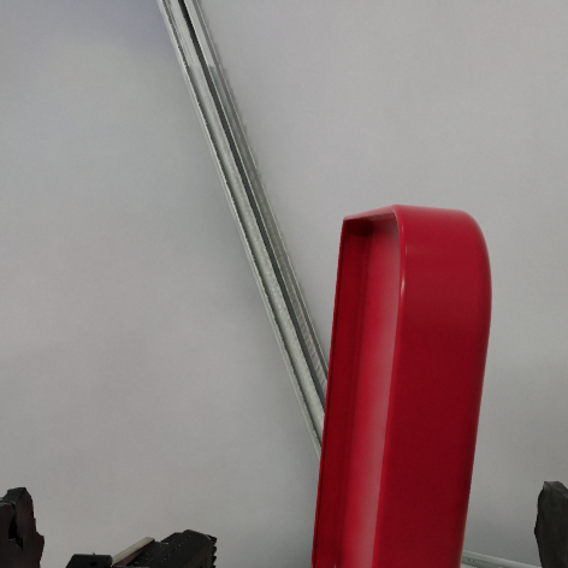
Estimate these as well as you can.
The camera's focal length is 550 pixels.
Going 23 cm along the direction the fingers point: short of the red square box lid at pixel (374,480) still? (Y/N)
N
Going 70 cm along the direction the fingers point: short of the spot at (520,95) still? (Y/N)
N
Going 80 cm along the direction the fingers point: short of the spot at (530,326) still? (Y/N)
N
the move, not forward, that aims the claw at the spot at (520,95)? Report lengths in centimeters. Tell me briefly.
About 14.5 cm right and 11.3 cm up.
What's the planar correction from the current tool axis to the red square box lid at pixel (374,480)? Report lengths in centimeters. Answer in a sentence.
Go 2.4 cm right and 4.9 cm down.
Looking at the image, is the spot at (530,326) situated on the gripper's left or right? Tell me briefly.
Right for the spot at (530,326).
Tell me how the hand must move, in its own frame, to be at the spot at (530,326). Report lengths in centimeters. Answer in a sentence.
You'd move 16.7 cm right, 5.6 cm down and 33.5 cm forward.
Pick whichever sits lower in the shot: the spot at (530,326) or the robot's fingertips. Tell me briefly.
The robot's fingertips are lower in the shot.
